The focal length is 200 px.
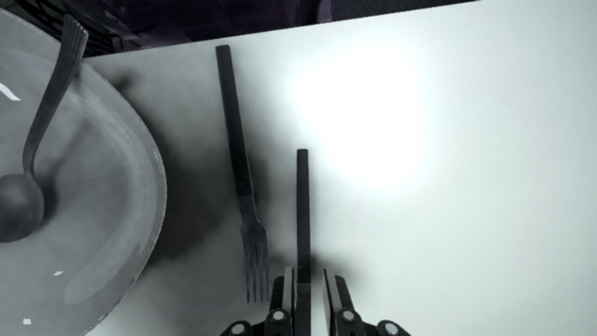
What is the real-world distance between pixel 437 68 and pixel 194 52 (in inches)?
7.13

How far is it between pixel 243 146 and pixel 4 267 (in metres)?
0.208

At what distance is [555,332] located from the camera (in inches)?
6.85

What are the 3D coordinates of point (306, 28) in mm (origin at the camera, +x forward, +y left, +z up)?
(145, -6, 102)

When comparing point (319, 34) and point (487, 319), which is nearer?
point (319, 34)

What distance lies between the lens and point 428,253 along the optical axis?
0.166m

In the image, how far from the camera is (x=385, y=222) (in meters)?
0.162

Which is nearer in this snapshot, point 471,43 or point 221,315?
point 471,43

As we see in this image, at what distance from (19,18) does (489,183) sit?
0.322m

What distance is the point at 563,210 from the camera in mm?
161

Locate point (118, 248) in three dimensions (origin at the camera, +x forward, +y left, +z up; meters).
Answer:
(0.144, 0.131, -0.059)

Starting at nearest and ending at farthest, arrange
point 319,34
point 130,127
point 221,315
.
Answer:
point 130,127, point 319,34, point 221,315

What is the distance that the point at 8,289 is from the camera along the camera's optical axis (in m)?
0.148

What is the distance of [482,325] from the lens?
6.83 inches

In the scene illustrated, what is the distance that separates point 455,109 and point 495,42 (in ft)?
0.178

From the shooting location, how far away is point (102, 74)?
0.489 ft

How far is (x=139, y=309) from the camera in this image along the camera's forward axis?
0.172 m
